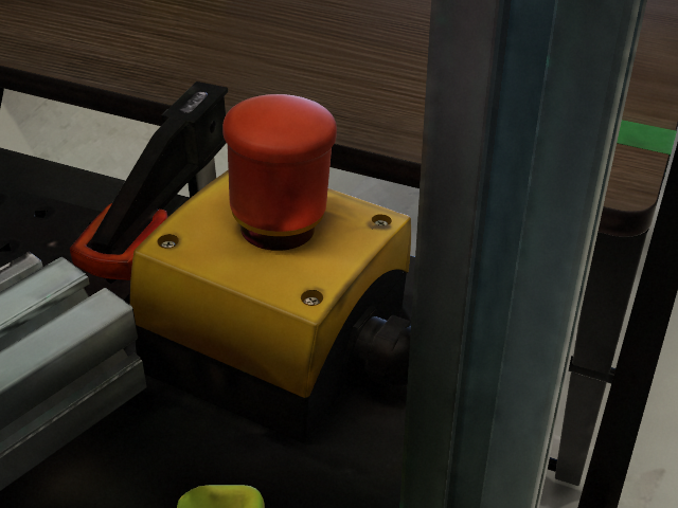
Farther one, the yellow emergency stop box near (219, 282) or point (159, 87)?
Point (159, 87)
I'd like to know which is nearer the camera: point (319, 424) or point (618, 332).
Point (319, 424)
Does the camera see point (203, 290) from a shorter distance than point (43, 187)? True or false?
True
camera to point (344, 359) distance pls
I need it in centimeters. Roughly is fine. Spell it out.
Thirty-five centimetres
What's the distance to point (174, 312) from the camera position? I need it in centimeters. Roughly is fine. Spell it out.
Thirty-four centimetres
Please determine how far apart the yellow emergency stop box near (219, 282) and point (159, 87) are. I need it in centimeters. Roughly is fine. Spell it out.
Twenty-four centimetres
